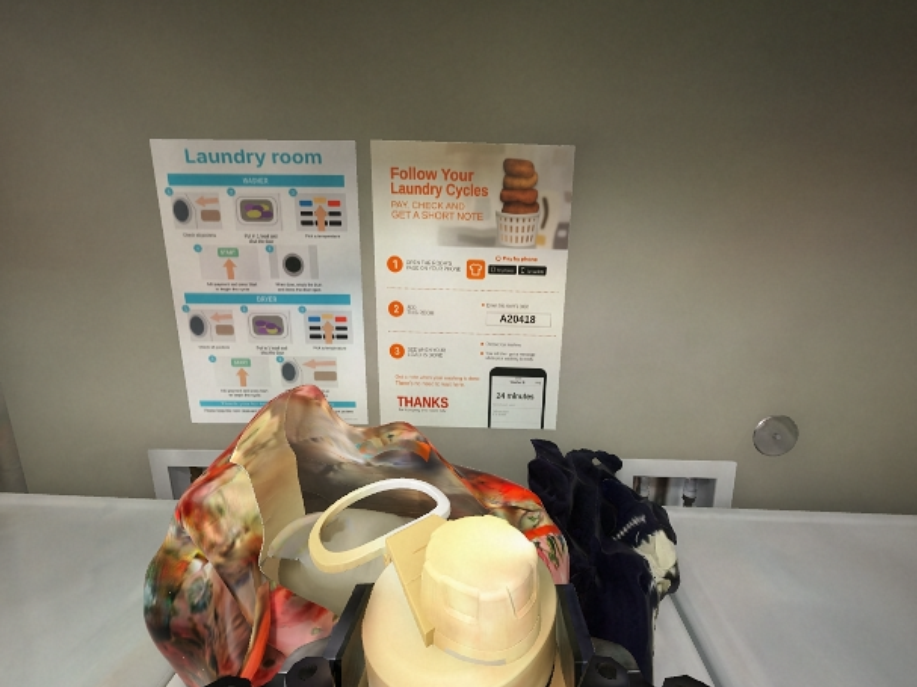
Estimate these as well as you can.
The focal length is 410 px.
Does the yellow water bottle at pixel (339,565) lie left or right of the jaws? left
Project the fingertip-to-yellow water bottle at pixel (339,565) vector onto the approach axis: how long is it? 13 mm
